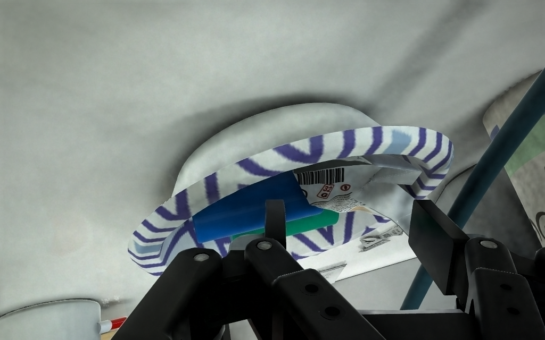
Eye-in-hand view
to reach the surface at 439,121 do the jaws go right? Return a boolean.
True
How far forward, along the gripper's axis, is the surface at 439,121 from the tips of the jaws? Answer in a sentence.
I'd say 5.9 centimetres.
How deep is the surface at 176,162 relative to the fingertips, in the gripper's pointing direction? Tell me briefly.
Roughly 1.5 centimetres ahead of the tips.
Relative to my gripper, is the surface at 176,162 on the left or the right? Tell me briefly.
Left, no doubt.
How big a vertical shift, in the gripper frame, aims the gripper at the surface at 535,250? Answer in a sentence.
Jog 6.4 centimetres down.
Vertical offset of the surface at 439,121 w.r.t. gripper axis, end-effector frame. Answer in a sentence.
Moving 2.9 centimetres up aligns it.
